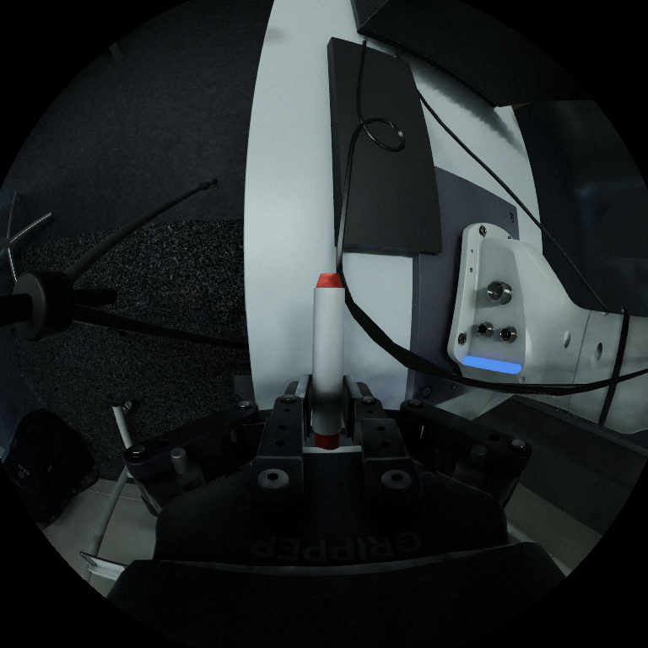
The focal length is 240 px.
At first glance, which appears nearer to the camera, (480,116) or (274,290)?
(274,290)

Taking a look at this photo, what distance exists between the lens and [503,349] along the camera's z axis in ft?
0.652

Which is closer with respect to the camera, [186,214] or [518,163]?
[518,163]

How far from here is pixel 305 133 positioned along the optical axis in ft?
0.610

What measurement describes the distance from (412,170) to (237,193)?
810 millimetres

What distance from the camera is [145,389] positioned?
0.790 metres

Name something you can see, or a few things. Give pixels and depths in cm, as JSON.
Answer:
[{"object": "white board", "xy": [121, 484], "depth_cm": 52.9}, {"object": "black bag", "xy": [80, 447], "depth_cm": 61.3}, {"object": "red capped white marker", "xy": [329, 413], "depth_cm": 13.3}]

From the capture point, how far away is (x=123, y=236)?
0.798ft

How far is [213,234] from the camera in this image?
0.801 meters

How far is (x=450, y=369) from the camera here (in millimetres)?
277

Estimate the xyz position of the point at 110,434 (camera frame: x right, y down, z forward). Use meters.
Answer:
(-1.008, 0.521, 0.741)

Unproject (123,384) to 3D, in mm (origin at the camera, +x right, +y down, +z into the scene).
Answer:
(-847, 255, 752)

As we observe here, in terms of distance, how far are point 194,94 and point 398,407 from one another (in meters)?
1.383

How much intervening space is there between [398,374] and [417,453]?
18.5cm

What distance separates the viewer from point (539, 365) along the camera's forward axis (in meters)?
0.164

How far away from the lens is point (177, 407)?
0.845 m

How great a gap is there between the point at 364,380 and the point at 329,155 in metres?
0.235

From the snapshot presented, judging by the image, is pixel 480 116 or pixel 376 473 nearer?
pixel 376 473
